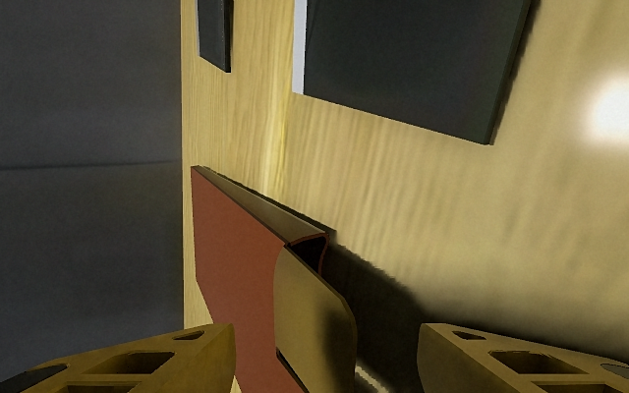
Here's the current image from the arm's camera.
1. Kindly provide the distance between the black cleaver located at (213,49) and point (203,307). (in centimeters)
about 26.8 cm
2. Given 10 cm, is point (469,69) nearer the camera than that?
yep
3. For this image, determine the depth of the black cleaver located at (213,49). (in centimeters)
about 22.3 cm
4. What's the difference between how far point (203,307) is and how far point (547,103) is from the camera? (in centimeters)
about 28.9 cm
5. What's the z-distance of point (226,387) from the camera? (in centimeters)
about 7.6 cm
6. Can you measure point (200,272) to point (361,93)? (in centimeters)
about 24.6 cm
